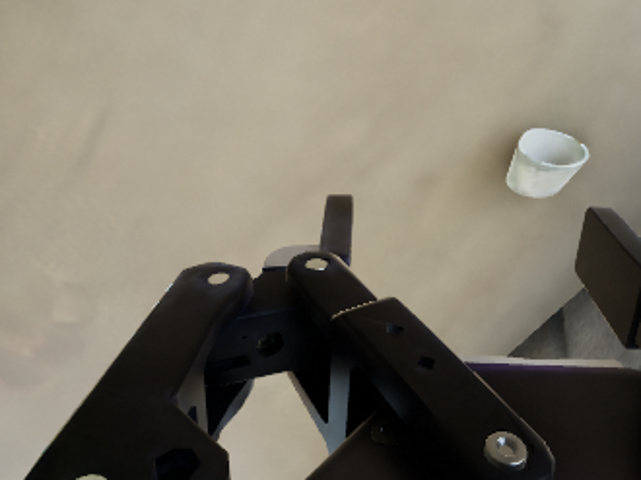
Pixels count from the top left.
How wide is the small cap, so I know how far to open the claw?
Looks like 2.4 cm.
